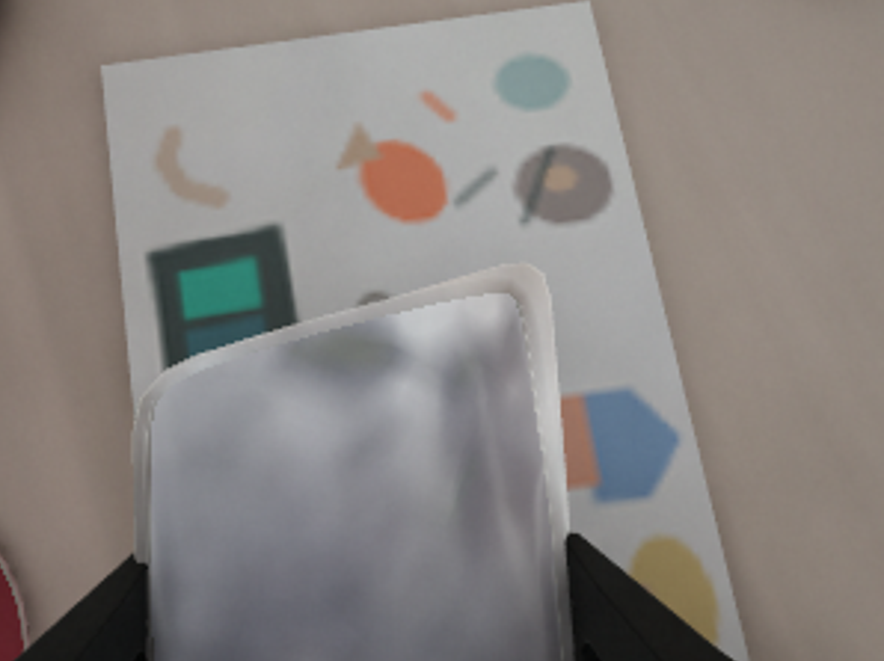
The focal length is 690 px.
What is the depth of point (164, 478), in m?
0.10
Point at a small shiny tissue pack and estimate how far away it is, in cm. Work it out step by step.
Position in the image: (292, 638)
Edges: (136, 562), (563, 541)
Apparent size = sqrt((563 - 136)^2 + (562 - 541)^2) = 428 px
True size: about 6.0 cm
Distance from the camera = focal length * true size / apparent size = 690 * 6.0 / 428 = 9.7 cm
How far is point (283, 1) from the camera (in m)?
0.22
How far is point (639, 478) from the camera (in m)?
0.18
